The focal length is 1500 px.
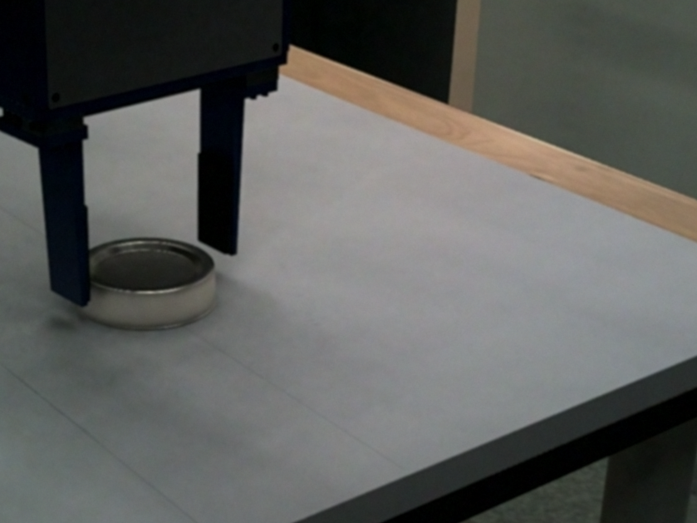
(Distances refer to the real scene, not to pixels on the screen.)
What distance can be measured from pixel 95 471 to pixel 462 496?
0.159 m

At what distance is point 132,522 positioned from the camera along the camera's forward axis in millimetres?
584

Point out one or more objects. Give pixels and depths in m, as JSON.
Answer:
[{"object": "silver metal lid", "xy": [174, 268], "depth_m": 0.767}]

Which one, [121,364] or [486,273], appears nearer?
[121,364]

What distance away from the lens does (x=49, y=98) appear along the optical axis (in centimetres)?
66.2

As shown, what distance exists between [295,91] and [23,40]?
1.529 ft

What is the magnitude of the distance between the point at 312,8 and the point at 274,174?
4.491 ft

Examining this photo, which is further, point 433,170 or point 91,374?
point 433,170

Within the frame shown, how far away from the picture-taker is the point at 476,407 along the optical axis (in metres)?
0.682

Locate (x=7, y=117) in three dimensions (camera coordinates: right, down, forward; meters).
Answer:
(-0.159, -0.067, 0.693)

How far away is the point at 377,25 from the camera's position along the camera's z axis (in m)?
2.201

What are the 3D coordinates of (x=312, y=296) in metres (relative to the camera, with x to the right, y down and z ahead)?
(-0.019, 0.018, 0.782)

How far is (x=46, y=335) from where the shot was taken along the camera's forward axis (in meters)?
0.727

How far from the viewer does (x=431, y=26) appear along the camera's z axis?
6.893ft

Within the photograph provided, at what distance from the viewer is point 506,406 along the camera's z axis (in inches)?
26.92

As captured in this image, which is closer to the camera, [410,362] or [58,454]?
[58,454]

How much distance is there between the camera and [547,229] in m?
0.882

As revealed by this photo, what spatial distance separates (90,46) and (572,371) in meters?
0.272
